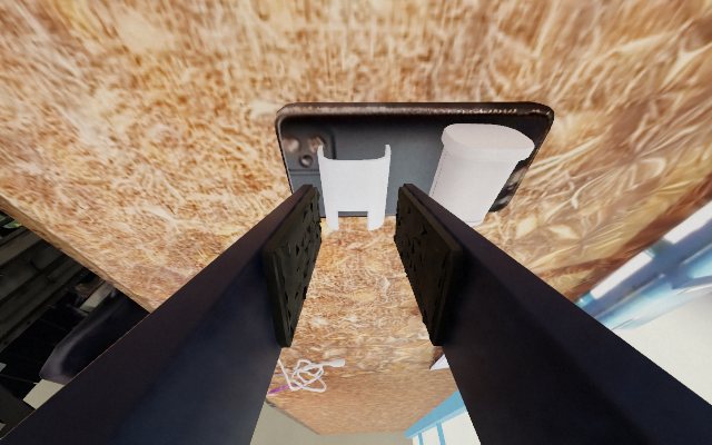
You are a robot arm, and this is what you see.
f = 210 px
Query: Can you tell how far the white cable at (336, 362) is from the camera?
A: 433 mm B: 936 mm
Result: A
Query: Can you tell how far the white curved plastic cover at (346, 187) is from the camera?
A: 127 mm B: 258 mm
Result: A
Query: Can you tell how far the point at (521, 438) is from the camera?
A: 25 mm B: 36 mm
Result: A
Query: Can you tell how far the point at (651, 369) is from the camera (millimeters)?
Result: 18 mm
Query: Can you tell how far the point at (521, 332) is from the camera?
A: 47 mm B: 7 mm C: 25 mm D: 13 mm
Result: C
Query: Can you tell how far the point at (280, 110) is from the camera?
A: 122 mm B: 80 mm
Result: A
